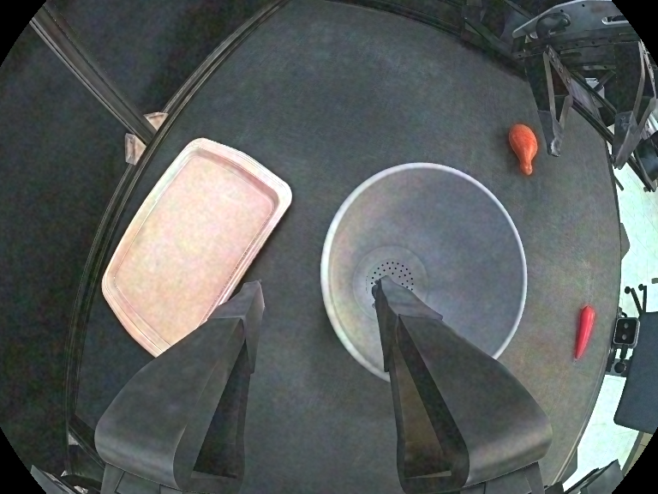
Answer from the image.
Question: camera to the pink tray at (204, 206) distance pls
Roughly is fine.
Answer: 24 cm

Question: What's the depth to the surface at (245, 301)? Roughly is fine.
Answer: 8 cm

Question: distance camera the surface at (327, 23)
Roughly is fine.
Answer: 32 cm

Question: Tell me how far into the scene the surface at (394, 104) sits, measured from the camera. Roughly is fine.
Answer: 28 cm

Question: Which one is closer up, the surface at (148, 260) or the surface at (402, 59)?
Answer: the surface at (148, 260)

Question: How far from the surface at (327, 23) is the surface at (316, 207)? Roughly is fine.
Answer: 34 cm

Question: what is distance between the surface at (402, 59) and the pink tray at (204, 206)
Roughly is fine.
Answer: 33 cm

Question: What distance separates the surface at (212, 157) from the camera? Roughly is fine.
Answer: 25 cm

